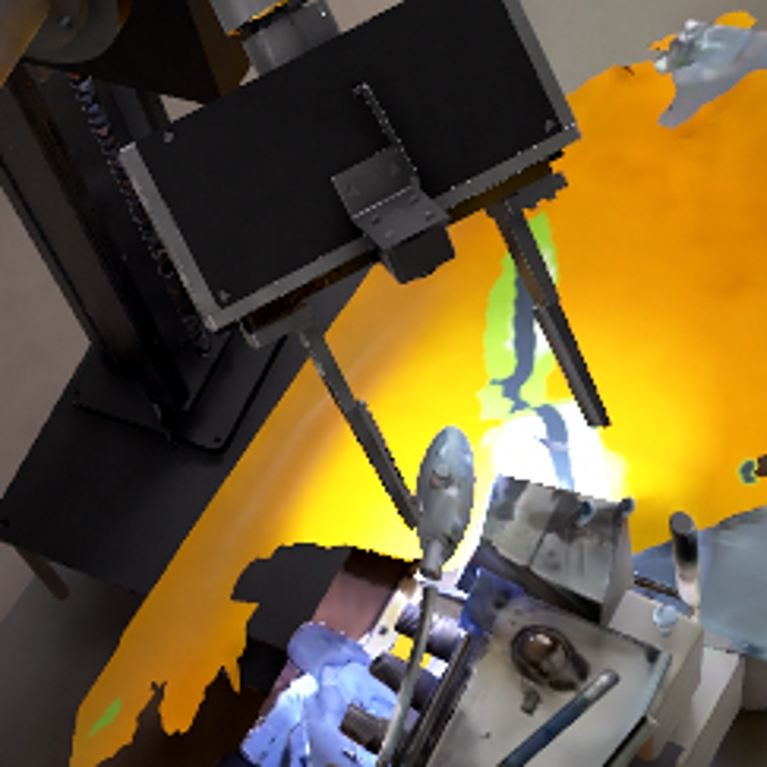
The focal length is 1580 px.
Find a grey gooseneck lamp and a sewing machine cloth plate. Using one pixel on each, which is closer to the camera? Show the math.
Grey gooseneck lamp: pixel (437, 484), depth ~ 81.7 cm
Sewing machine cloth plate: pixel (746, 610), depth ~ 92.9 cm
Depths: 81.7 < 92.9
Closer: grey gooseneck lamp
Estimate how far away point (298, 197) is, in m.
0.60
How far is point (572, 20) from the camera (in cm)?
221.9
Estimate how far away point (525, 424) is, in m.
1.02
